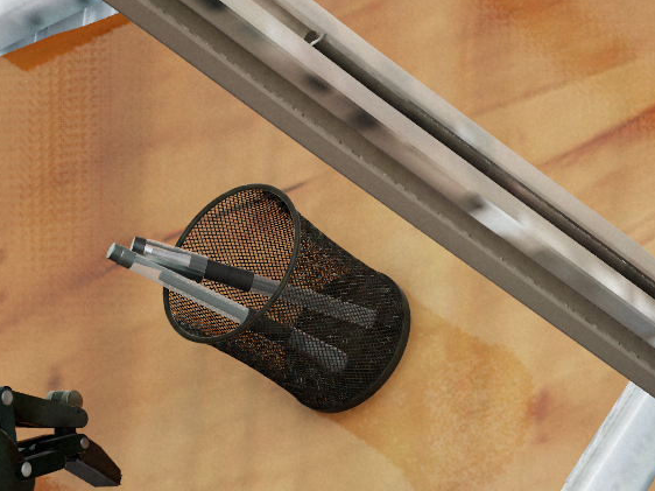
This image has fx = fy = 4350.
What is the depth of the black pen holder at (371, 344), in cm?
230.5
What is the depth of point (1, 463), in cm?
223.2
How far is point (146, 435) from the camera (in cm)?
241.0
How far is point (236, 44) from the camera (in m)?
1.419
